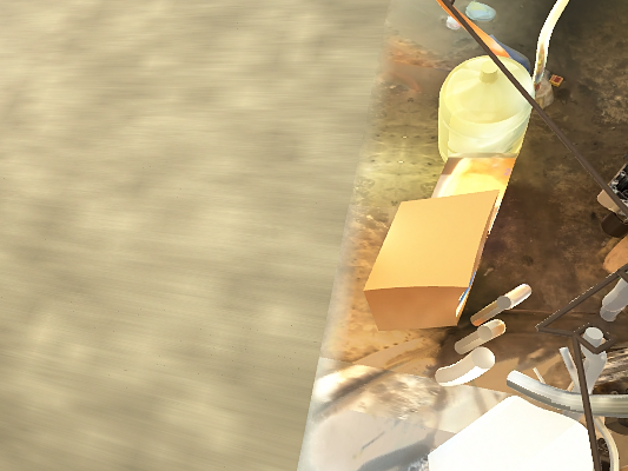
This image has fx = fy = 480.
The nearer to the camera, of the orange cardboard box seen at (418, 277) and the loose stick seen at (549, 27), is the orange cardboard box.
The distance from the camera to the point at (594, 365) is 4.1 feet.
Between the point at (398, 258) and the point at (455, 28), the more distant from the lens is the point at (455, 28).
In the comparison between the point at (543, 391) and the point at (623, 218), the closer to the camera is the point at (543, 391).
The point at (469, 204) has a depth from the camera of 4.7 feet.
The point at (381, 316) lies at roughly 5.5 feet from the camera.
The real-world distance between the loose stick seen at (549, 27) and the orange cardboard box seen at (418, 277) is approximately 3.7 feet.
